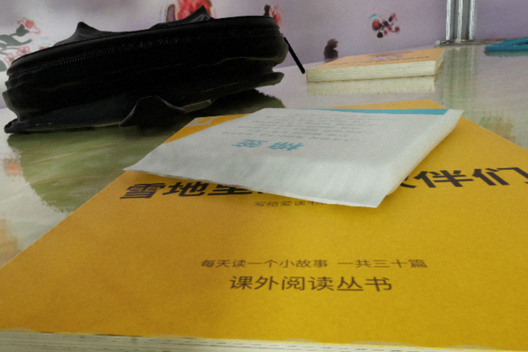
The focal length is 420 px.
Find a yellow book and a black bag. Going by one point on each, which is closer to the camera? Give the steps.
Yellow book: pixel (381, 69), depth ≈ 47.0 cm
Black bag: pixel (100, 92), depth ≈ 31.8 cm
Compare the depths: 31.8 < 47.0
Answer: black bag
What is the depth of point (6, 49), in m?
0.658
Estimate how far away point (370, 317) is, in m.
0.067
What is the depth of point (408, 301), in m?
0.070
